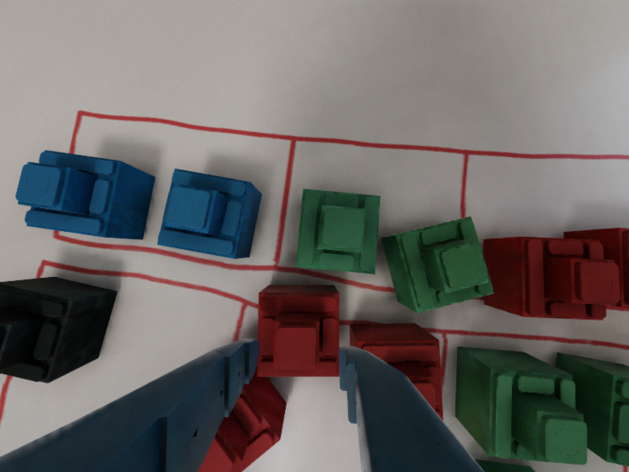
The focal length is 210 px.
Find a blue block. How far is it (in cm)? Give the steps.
Location: (225, 206)
Endpoints: (203, 253), (217, 176)
Apparent span = √((217 - 203)² + (253 - 176)²) = 78 px
Actual span ≈ 3.1 cm
Depth = focal length × actual span / apparent span = 210 × 3.1 / 78 = 8.3 cm
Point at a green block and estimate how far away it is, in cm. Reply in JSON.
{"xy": [533, 410], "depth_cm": 7.3}
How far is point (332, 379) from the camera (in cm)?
10.0
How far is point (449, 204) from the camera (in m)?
0.107
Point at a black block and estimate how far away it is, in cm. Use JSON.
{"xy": [53, 322], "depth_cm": 8.1}
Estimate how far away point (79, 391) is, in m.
0.099
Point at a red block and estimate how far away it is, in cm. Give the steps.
Location: (301, 315)
Endpoints: (258, 331), (338, 331)
Apparent span = 338 - 258 = 80 px
Actual span ≈ 3.1 cm
Depth = focal length × actual span / apparent span = 210 × 3.1 / 80 = 8.1 cm
